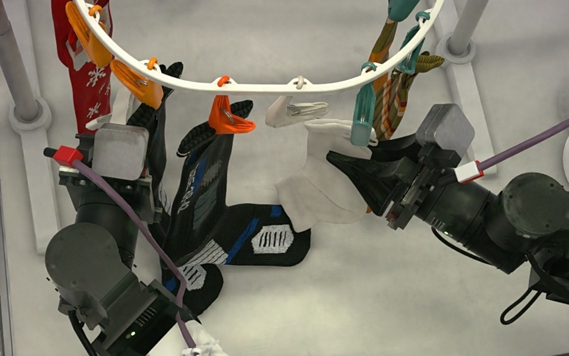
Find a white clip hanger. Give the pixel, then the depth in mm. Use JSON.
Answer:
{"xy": [412, 45], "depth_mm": 719}

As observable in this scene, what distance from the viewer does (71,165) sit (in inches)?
27.42

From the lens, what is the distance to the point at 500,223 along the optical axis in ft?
2.450

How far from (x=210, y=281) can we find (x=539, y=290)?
1.286ft

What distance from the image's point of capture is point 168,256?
36.31 inches

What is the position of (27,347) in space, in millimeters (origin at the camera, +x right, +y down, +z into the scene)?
(-291, 192, 991)

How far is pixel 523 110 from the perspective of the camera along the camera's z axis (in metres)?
1.171

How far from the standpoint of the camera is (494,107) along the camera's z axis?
3.832 feet

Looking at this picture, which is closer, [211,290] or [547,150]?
[211,290]

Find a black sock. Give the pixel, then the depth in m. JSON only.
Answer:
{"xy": [235, 231], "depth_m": 1.010}

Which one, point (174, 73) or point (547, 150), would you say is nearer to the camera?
point (174, 73)

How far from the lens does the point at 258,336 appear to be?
1023 millimetres

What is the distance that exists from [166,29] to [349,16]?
9.77 inches

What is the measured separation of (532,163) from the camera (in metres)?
1.143

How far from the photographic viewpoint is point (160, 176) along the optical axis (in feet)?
2.831

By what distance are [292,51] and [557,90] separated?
365mm

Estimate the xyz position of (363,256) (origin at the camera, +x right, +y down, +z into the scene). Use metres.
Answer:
(0.096, 0.096, 1.072)

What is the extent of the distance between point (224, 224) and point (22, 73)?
0.277m

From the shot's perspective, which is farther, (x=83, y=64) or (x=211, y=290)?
(x=211, y=290)
